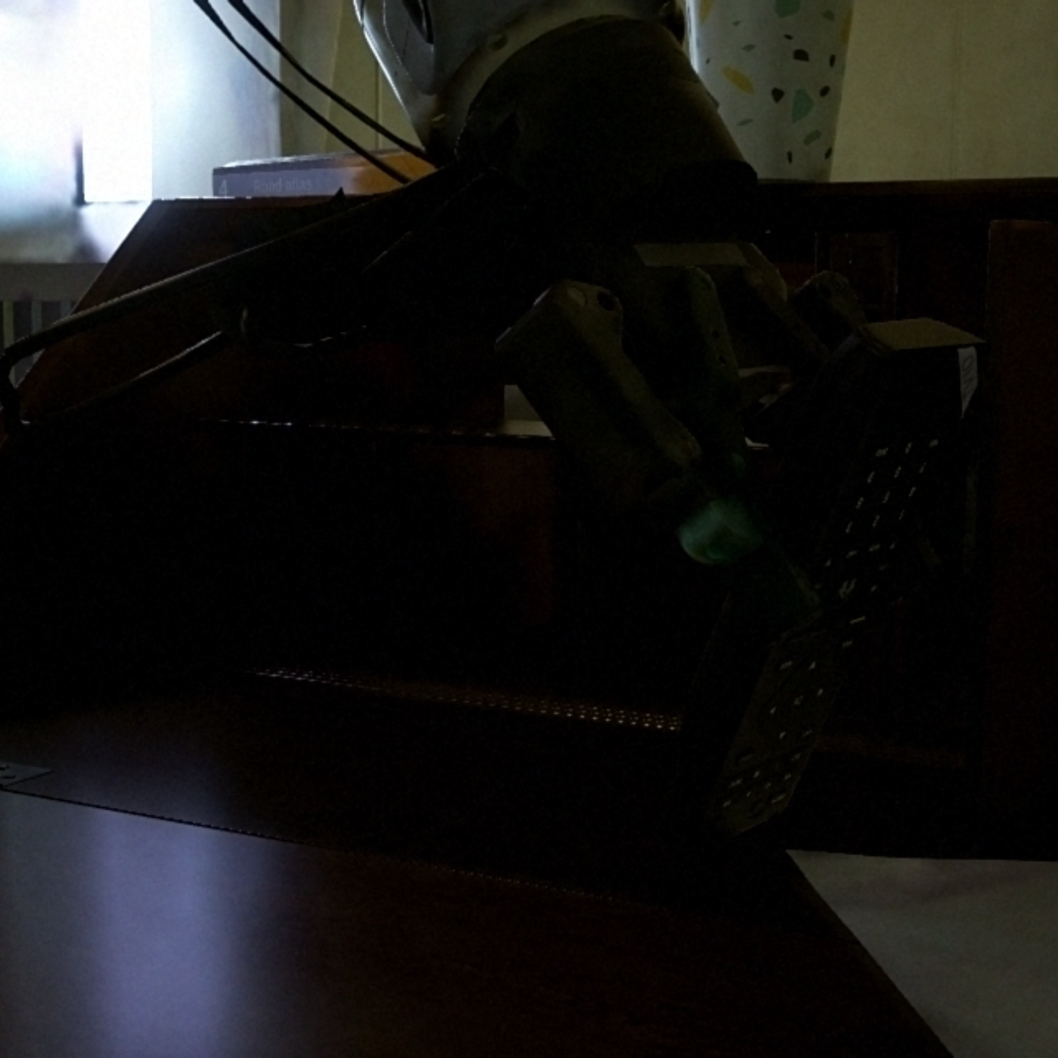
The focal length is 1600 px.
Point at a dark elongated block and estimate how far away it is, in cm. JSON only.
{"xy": [739, 711], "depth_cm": 43.4}
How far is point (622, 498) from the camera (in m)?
0.408
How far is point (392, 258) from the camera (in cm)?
45.1
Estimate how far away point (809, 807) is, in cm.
63.4
